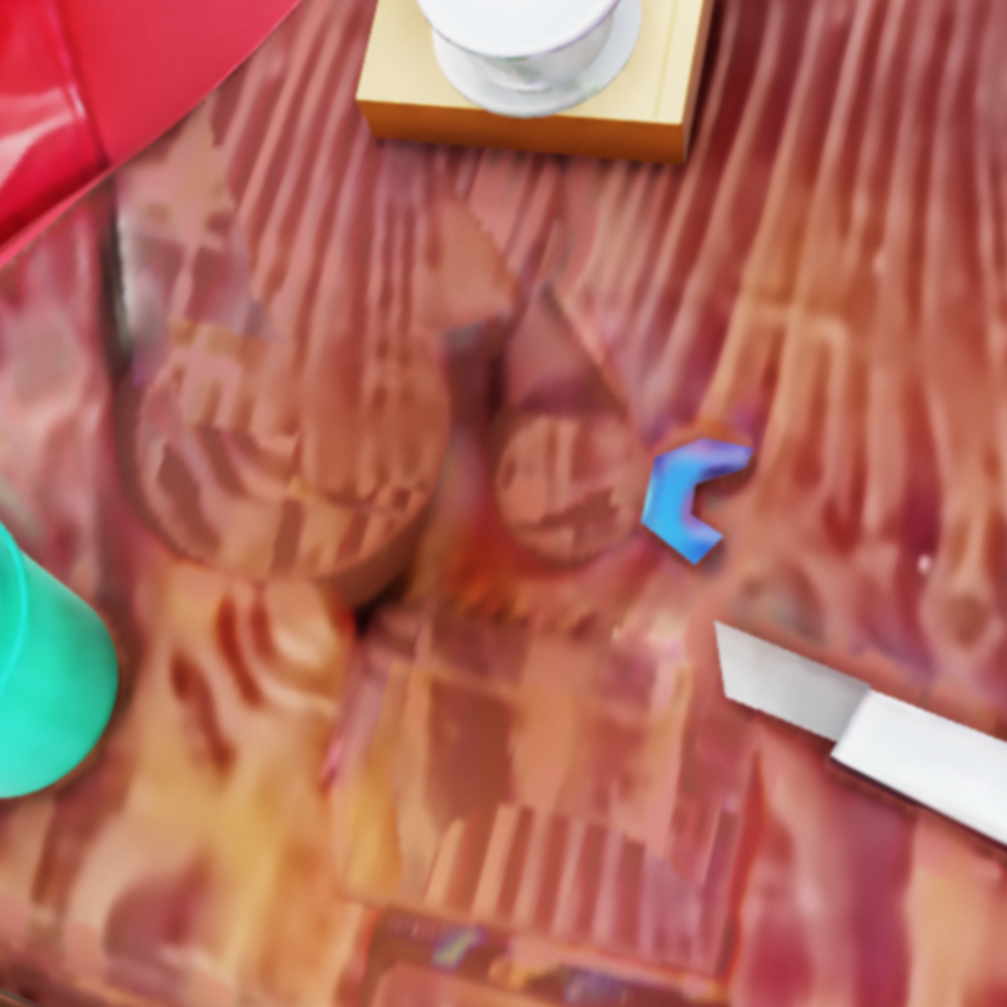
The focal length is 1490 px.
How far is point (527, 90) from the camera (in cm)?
38.8
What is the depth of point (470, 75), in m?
0.393
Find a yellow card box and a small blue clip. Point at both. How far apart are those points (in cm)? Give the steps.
Yellow card box: pixel (636, 126), depth ≈ 38.4 cm
Small blue clip: pixel (669, 487), depth ≈ 36.6 cm
Offset in the image plane ≈ 9.4 cm
Depth offset = 38.4 - 36.6 = 1.8 cm
Total distance = √(offset in the image plane² + depth offset²) = √(9.4² + 1.8²) = 9.6 cm
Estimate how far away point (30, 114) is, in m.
0.415
